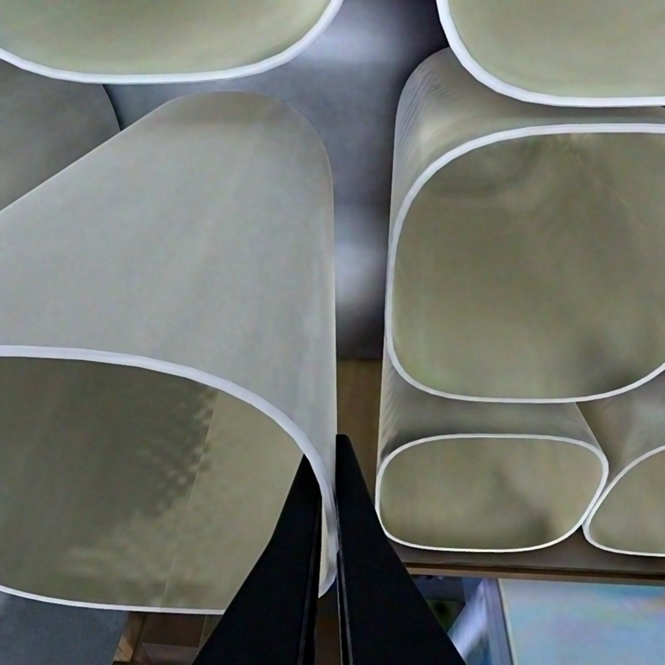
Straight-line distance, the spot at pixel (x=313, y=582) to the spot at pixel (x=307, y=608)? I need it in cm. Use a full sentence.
The vector from the spot at pixel (x=313, y=582) to the spot at pixel (x=307, y=608) has a length of 2.8 centimetres.
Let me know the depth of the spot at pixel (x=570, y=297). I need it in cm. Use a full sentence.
The spot at pixel (x=570, y=297) lies at roughly 22.4 centimetres from the camera.
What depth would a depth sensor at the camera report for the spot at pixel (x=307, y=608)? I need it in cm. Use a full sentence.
From the viewpoint of this photo, the spot at pixel (x=307, y=608) is 8.3 centimetres away.
